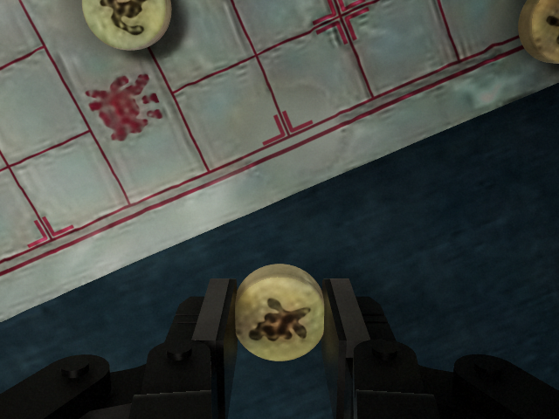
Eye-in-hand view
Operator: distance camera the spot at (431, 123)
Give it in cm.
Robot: 19.3 cm
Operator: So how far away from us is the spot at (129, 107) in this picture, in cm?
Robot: 19.0 cm
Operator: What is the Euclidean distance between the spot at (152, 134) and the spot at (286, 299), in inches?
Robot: 3.0 in
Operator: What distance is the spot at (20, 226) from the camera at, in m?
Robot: 0.200 m
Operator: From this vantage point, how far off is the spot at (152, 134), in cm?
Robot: 19.2 cm
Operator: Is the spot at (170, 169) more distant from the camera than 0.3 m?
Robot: no
